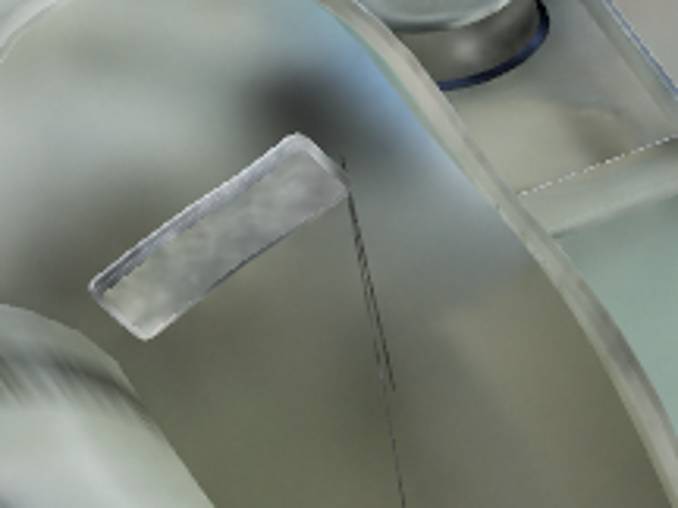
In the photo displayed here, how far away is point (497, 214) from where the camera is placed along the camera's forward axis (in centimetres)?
55.7

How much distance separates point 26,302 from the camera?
0.555m

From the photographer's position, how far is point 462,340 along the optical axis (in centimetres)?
56.1

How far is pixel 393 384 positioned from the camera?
56.2cm

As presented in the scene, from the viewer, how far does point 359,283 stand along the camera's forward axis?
0.558 m

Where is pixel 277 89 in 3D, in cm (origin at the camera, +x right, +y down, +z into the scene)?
(-0.5, -1.2, 54.9)

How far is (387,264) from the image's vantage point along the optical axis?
557 millimetres

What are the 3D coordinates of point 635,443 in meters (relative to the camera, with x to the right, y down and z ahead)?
(0.023, 0.015, 0.568)

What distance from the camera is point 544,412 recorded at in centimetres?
56.5

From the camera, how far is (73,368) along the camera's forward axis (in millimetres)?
548

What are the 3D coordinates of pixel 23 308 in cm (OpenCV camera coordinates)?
(-2.4, 0.4, 55.5)

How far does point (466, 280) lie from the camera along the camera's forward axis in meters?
0.559
